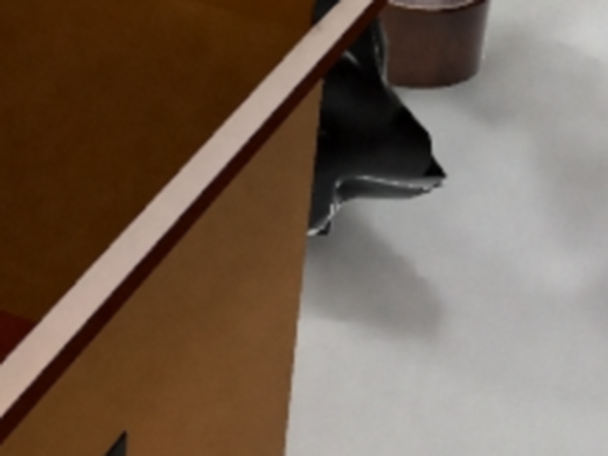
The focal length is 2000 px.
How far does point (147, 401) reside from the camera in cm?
64.8

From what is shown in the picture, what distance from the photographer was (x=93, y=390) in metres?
0.599

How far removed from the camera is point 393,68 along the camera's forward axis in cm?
113.0

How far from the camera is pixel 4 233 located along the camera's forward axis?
0.827m

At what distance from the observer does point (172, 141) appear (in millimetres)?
769

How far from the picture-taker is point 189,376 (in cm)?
68.2

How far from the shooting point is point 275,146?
0.701 metres

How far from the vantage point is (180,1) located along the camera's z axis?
0.736m

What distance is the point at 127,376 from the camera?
2.047 ft
